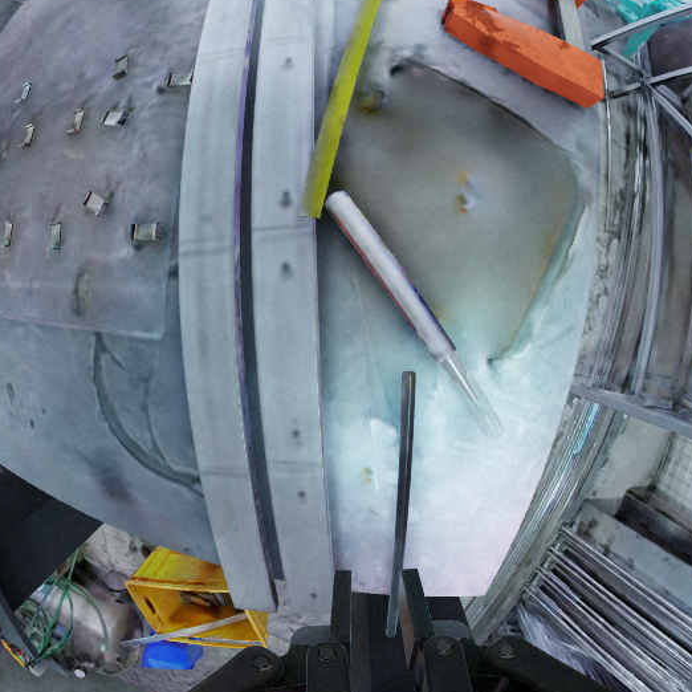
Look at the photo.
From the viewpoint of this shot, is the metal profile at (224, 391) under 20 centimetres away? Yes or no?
yes
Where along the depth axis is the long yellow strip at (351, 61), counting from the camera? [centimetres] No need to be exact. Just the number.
12
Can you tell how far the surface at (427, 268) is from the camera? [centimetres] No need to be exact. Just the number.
14
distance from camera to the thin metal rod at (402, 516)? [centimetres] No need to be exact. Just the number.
15
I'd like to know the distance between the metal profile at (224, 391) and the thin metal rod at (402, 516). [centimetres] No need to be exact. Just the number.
10
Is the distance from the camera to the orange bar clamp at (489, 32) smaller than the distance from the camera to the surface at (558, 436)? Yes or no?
yes
